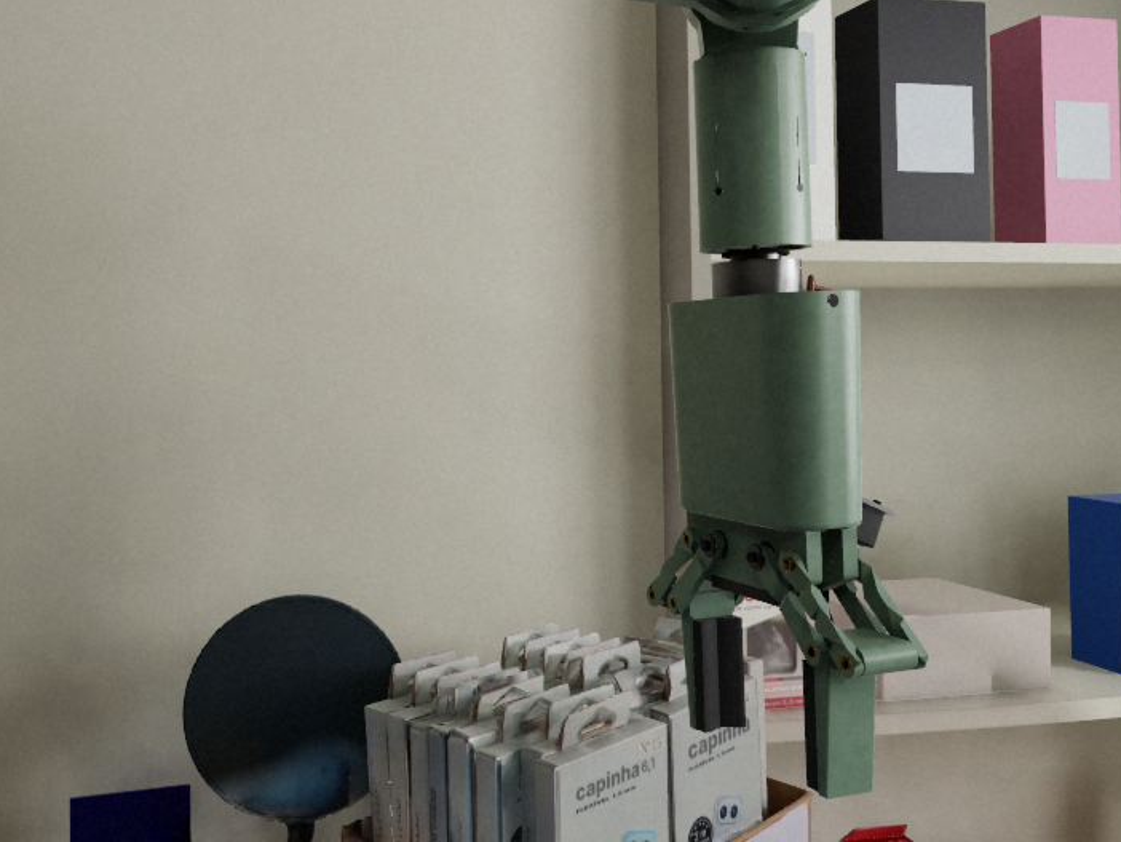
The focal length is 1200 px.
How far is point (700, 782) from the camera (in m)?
0.65
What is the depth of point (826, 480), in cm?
46.1
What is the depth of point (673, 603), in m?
0.55
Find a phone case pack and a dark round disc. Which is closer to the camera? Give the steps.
Phone case pack: at (395, 745), depth ≈ 64.4 cm
Dark round disc: at (310, 673), depth ≈ 70.9 cm
Compare the depths: 64.4 < 70.9
Closer: phone case pack
